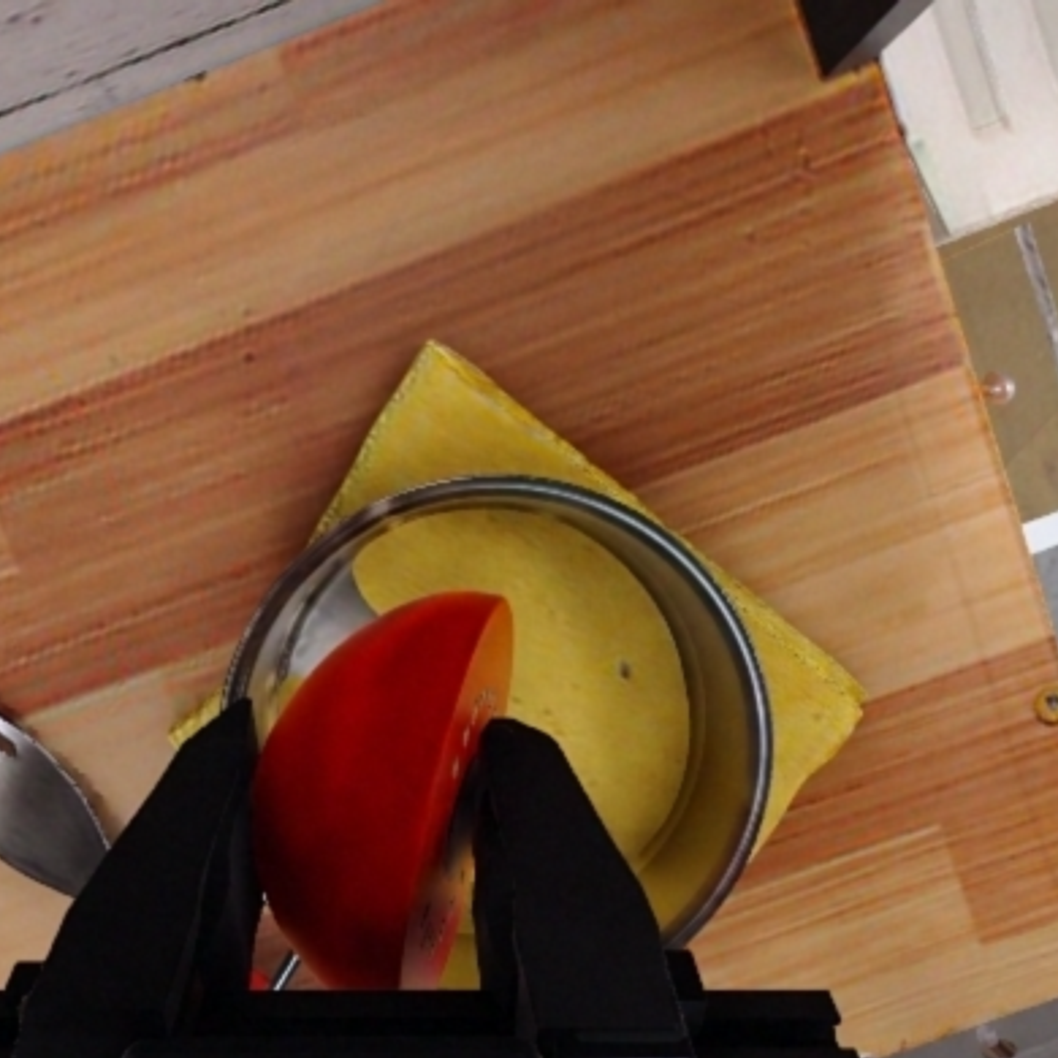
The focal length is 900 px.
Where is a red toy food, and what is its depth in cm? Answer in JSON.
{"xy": [373, 733], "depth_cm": 10.5}
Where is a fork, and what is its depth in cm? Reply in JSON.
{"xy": [55, 817], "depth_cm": 19.5}
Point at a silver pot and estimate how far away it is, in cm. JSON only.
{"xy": [283, 644], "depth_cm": 18.6}
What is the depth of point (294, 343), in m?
0.19
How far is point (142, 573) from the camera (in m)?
0.19
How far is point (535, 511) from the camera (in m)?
0.18
